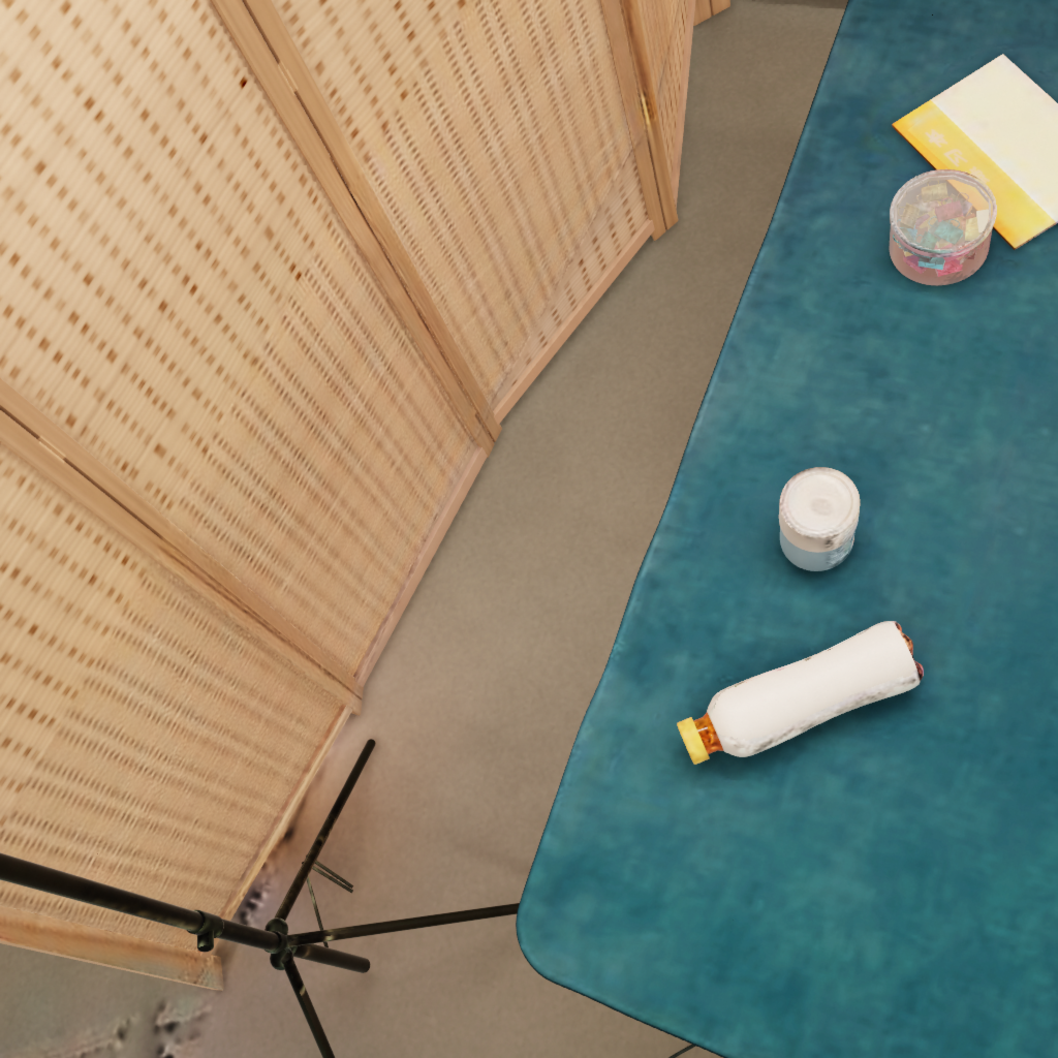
Quick question, how long is the white drink bottle at [752, 722]?
a: 0.4 metres
b: 0.7 metres
c: 0.2 metres
c
Would the white drink bottle at [752, 722] go between two walls 0.1 metres apart?
a: Yes
b: No
a
Can you see whether the white drink bottle at [752, 722] or the black tripod at [281, 941] is farther from the camera?
a: the black tripod
b: the white drink bottle
a
